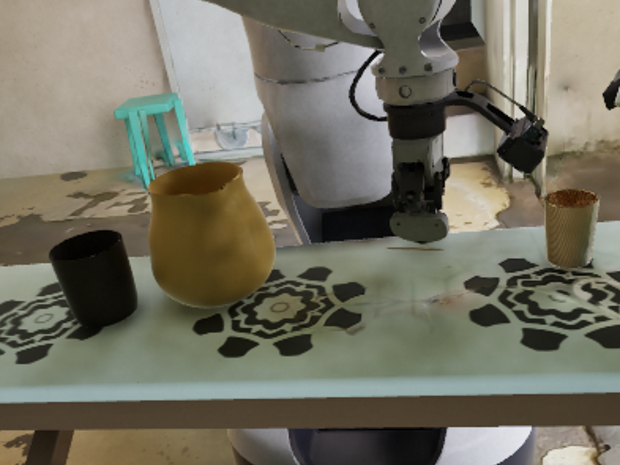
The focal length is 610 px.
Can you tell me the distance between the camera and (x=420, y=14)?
522 mm

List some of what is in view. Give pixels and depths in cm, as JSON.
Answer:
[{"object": "mustard-orange jug", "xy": [209, 218], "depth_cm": 58.0}]

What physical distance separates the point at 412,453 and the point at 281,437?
0.243 meters

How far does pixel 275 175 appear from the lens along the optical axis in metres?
0.959

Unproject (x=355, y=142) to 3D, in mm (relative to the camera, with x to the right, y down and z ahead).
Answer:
(62, -122, 841)

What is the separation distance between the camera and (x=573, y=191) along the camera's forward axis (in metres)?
0.600

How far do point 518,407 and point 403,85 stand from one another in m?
0.297

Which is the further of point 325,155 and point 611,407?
point 325,155

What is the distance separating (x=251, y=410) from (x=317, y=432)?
2.289 feet

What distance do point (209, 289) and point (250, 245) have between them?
0.191 feet

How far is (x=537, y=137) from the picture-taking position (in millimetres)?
568

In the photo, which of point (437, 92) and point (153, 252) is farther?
point (153, 252)

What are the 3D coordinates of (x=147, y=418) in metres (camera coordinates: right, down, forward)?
(-0.146, 0.168, 0.544)

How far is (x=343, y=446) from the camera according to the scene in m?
1.132

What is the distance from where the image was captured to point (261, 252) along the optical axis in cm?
61.1

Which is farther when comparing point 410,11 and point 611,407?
point 410,11

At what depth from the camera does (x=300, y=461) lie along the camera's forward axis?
103.3cm

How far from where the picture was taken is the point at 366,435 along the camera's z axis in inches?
45.23
